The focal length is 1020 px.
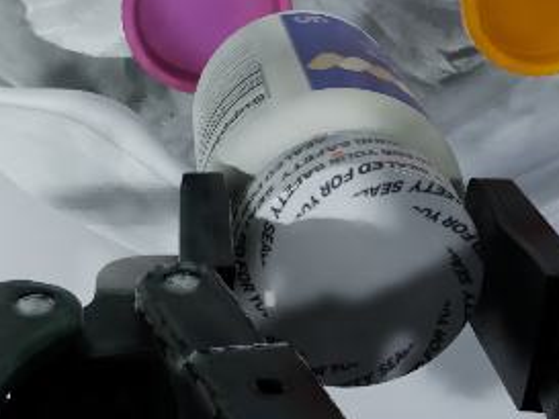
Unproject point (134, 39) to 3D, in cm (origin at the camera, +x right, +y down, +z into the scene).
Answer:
(-4.4, -5.1, 30.6)

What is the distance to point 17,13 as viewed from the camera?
0.353 metres

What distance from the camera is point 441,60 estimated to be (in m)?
0.376

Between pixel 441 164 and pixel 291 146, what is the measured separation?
0.083 feet

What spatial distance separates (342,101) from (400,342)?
41mm

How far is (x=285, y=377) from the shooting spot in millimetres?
102

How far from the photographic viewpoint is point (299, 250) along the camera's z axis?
158mm

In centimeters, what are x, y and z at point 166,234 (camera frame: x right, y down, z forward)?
(-3.6, 0.8, 31.8)

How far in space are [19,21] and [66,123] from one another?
7.6cm

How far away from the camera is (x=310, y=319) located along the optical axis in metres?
0.163

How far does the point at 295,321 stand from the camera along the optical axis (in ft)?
0.535

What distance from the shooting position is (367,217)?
15.7 cm

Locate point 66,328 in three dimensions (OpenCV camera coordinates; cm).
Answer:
(-2.5, 1.4, 11.6)

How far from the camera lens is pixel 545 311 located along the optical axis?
142mm

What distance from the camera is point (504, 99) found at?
1.255ft
